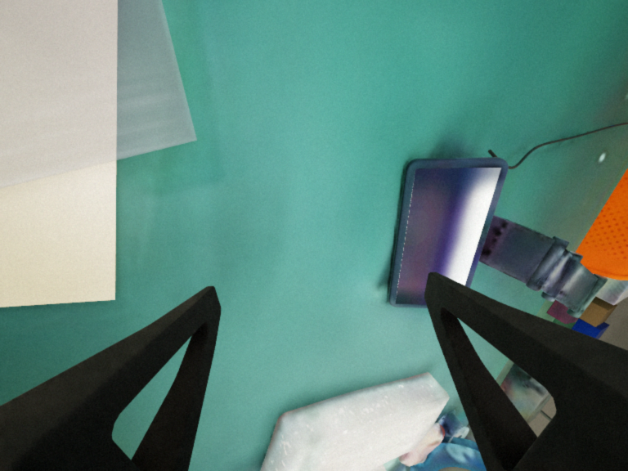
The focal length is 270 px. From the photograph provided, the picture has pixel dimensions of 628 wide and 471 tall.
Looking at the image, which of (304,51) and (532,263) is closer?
(304,51)

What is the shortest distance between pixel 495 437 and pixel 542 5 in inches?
12.78

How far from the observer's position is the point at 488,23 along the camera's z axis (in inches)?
8.40

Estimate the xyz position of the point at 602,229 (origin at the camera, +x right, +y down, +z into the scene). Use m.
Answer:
(0.613, -0.013, 0.583)

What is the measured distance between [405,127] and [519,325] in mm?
189

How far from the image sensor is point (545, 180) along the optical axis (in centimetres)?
36.6

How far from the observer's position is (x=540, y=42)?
24.9cm

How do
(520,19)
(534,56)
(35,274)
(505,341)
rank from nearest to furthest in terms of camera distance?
(505,341) < (35,274) < (520,19) < (534,56)

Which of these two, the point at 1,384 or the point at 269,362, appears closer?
the point at 1,384

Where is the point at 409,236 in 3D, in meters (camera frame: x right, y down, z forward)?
(0.092, 0.001, 0.264)

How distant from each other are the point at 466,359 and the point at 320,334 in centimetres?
20.8

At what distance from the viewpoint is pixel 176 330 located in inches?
3.29

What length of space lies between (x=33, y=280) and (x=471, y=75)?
0.33m

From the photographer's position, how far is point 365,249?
0.26m

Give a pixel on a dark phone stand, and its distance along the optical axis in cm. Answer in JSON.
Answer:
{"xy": [503, 244], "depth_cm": 25.9}

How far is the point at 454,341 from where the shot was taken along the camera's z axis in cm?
9.9

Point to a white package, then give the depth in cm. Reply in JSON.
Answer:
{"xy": [377, 423], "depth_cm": 35.9}

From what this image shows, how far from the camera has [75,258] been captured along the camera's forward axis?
6.00 inches

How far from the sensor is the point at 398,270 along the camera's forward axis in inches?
11.24
